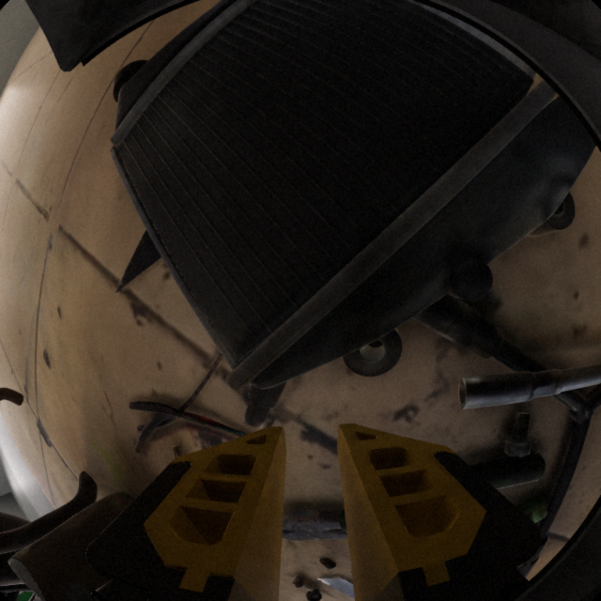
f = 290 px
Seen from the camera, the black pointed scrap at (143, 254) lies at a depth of 6.5 inches.
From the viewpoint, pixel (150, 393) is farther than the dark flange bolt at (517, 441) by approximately 3.2 inches.
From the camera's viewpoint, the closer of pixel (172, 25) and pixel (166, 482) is pixel (166, 482).
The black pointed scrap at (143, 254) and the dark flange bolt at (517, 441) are 9.0 inches apart.
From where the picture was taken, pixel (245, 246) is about 4.0 inches away.
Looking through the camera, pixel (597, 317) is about 3.4 inches away.
